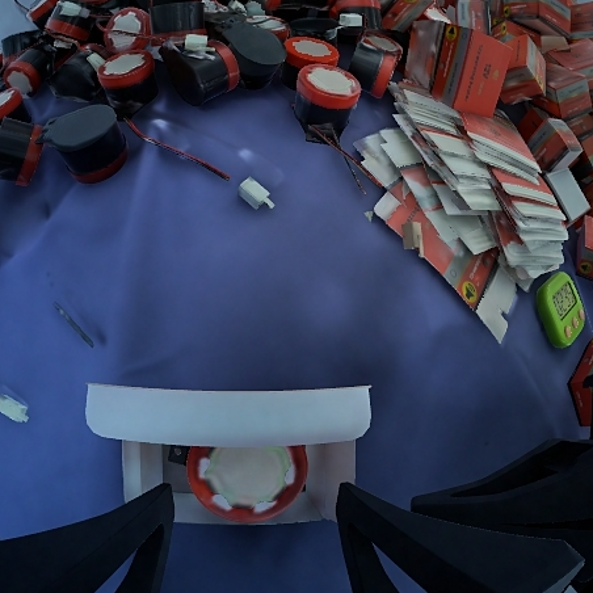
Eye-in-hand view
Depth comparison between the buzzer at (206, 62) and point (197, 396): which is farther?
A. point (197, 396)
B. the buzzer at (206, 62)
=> B
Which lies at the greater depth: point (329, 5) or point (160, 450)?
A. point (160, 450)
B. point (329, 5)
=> B
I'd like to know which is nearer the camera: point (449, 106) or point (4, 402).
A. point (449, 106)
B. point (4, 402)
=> B
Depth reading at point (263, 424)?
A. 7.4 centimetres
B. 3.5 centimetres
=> A
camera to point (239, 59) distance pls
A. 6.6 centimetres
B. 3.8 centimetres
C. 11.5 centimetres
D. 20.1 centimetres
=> D
